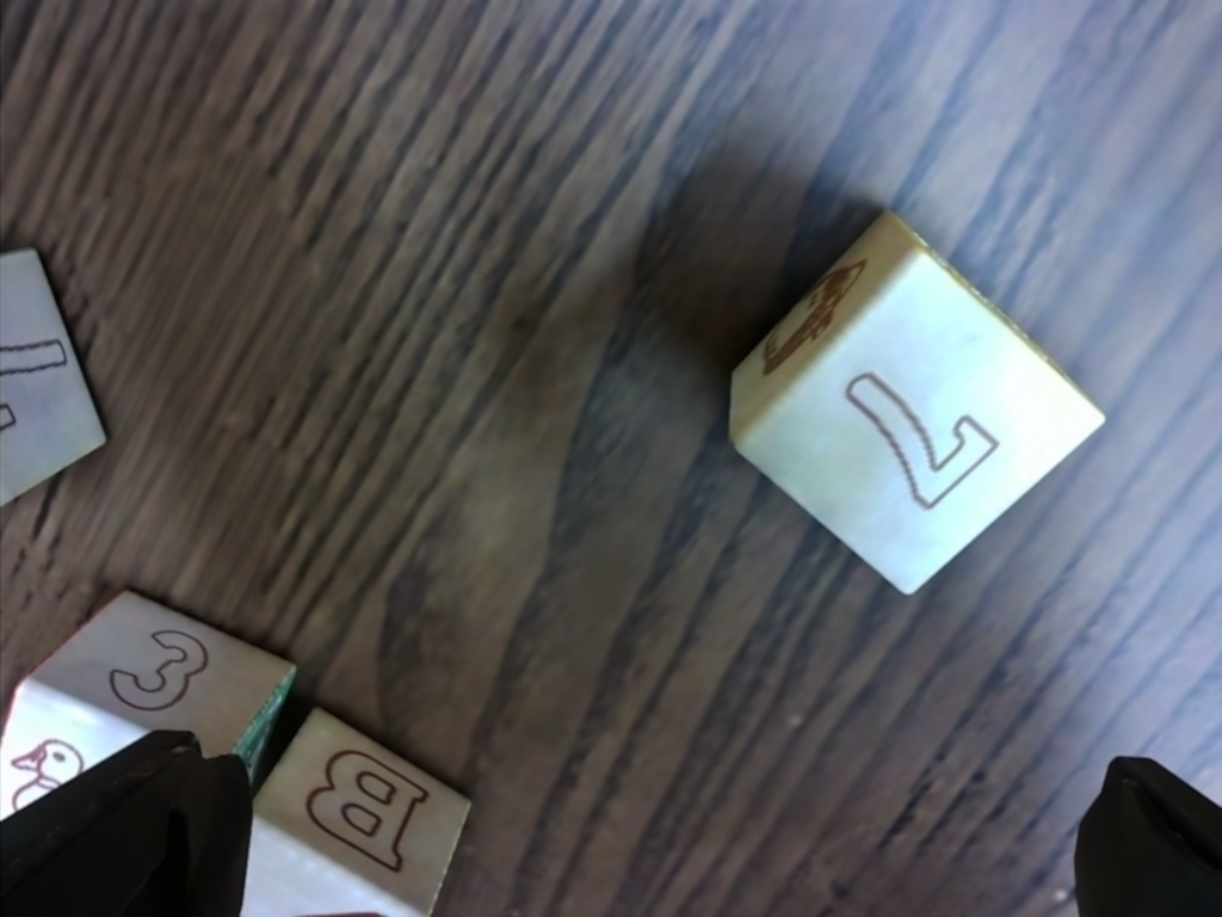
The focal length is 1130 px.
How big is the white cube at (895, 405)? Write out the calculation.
Physical size ≈ 3.7 cm
Edge pixels: (792, 308), (1005, 509)
Apparent size = √((1005 - 792)² + (509 - 308)²) = 293 px
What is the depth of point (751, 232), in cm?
15.2
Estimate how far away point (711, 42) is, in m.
0.14
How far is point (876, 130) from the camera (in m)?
0.15
